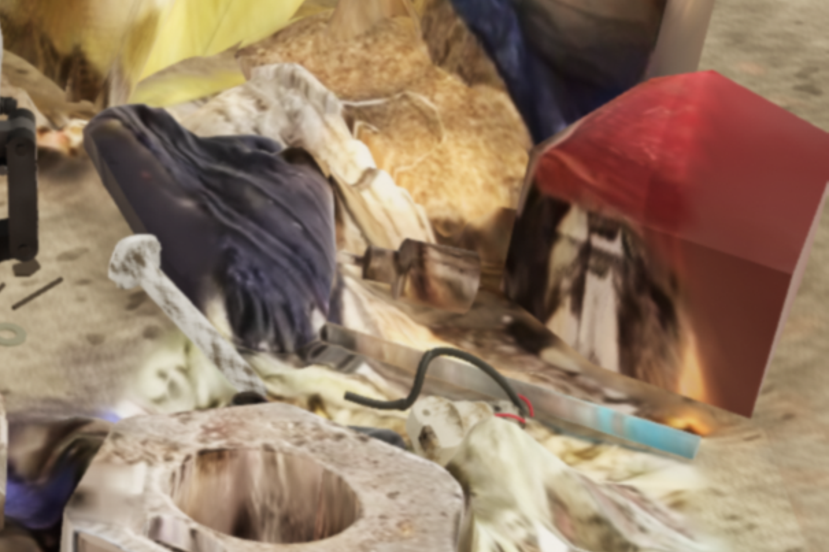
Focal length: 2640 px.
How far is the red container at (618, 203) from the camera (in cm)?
178.1
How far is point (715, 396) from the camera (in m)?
1.71
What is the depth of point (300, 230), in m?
1.75
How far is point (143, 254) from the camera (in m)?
1.74
